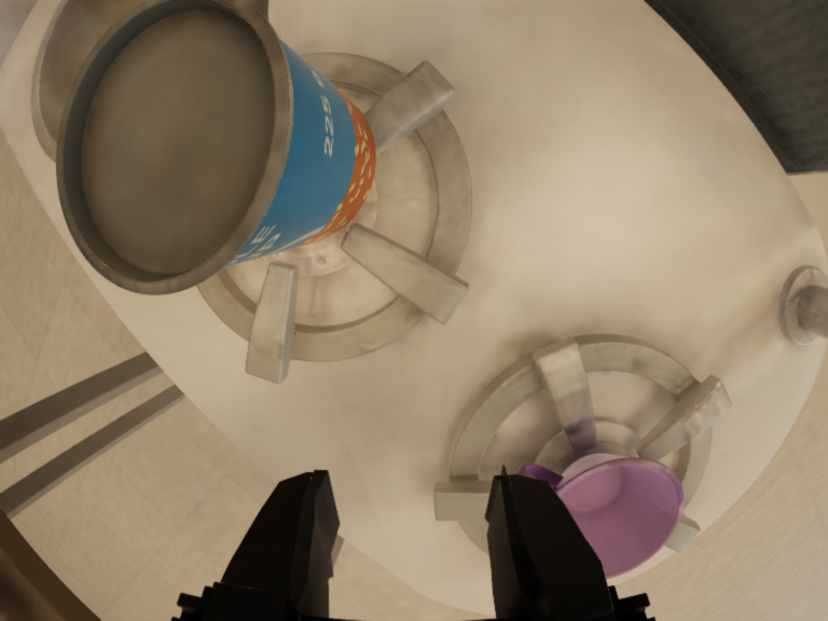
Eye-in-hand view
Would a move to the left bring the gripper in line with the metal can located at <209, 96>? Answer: yes
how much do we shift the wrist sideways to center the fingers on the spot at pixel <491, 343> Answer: right: 1.3 in
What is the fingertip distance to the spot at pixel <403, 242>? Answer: 3.9 in
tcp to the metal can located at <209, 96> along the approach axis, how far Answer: 0.5 in
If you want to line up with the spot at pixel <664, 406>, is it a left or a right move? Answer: right
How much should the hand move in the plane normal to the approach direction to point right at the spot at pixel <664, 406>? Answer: right: 4.6 in and down: 1.0 in
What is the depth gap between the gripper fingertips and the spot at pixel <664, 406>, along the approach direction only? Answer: 2.3 in
